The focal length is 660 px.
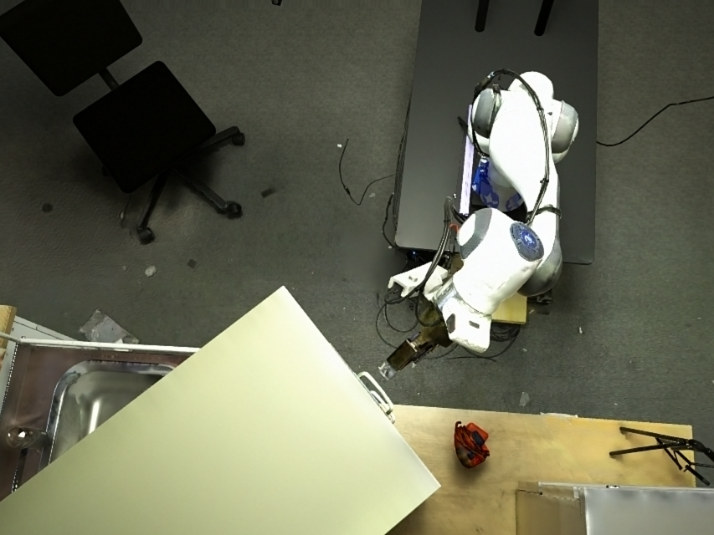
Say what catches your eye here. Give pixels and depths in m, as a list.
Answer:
- chair (86, 38): 2.370 m

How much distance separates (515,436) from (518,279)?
0.826 m

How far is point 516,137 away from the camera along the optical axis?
116.1 centimetres

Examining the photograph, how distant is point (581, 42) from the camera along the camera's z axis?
2.197 metres

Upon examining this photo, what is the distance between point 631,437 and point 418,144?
1.076 m

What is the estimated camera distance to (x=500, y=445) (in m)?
1.672

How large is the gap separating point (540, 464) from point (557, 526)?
0.497 metres

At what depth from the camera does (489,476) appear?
1652mm

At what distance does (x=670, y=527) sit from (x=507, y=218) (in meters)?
0.521

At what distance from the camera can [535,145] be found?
1159 mm

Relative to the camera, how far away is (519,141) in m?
1.159

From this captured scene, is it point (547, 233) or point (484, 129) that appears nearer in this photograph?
point (547, 233)

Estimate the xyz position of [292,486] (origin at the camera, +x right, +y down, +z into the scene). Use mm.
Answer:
(-92, 314, 938)

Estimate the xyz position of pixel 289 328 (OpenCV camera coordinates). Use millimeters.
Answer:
(-104, 94, 1008)

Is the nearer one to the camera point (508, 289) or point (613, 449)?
point (508, 289)

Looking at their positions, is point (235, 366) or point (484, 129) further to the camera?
point (484, 129)

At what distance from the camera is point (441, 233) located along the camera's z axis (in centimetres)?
203.0

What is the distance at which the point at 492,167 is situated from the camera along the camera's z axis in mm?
1805
